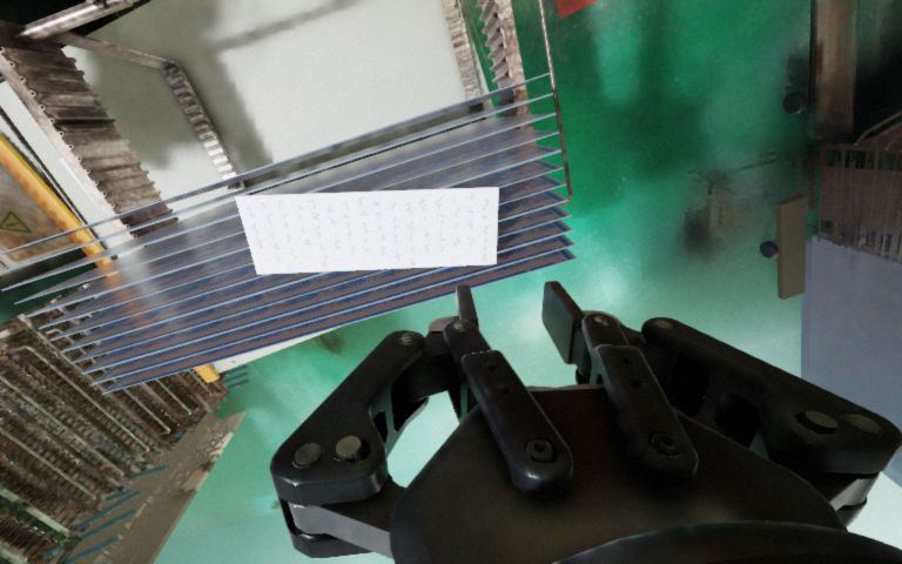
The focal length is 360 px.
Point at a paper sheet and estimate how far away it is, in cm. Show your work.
Pixel: (283, 229)
Opposite edges: (246, 235), (497, 226)
Apparent span = √((497 − 246)² + (235 − 226)²) = 251 px
Physical span ≈ 21.4 cm
Depth = focal length × physical span ÷ apparent span = 360 × 21.4 ÷ 251 = 30.7 cm
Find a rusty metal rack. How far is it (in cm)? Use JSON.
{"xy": [80, 133], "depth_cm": 41.8}
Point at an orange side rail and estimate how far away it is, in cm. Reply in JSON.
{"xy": [60, 213], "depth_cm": 63.8}
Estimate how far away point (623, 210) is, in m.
1.540
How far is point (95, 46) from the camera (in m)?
0.439
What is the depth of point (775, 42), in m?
1.299
